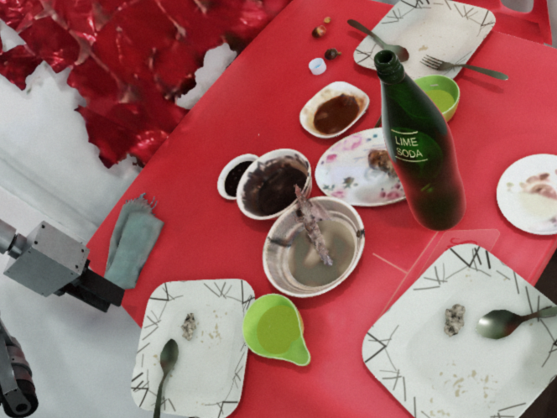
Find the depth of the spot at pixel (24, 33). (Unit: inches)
Approximately 29.6 in
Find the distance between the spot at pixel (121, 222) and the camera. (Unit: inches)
Approximately 37.8 in
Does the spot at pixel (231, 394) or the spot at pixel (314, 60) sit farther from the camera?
The spot at pixel (314, 60)
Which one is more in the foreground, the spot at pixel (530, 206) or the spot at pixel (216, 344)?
The spot at pixel (530, 206)
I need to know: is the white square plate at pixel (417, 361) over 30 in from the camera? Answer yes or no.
No
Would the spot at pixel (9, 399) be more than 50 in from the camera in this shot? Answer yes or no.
No
